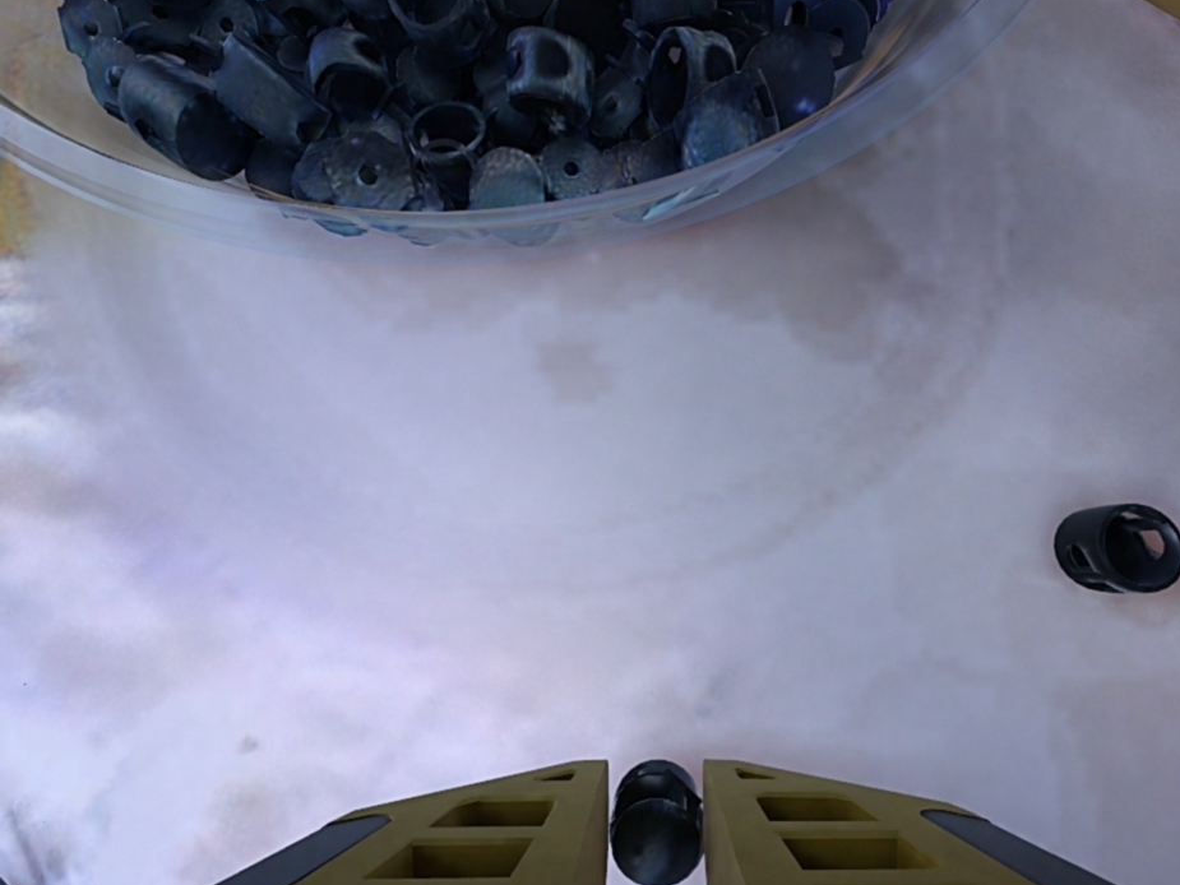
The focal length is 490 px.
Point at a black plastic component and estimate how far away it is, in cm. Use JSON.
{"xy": [647, 842], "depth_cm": 7.0}
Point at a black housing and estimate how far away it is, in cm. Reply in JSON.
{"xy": [1101, 550], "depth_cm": 8.8}
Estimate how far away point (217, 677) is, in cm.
9.4
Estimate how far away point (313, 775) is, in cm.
9.1
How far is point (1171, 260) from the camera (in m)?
0.11
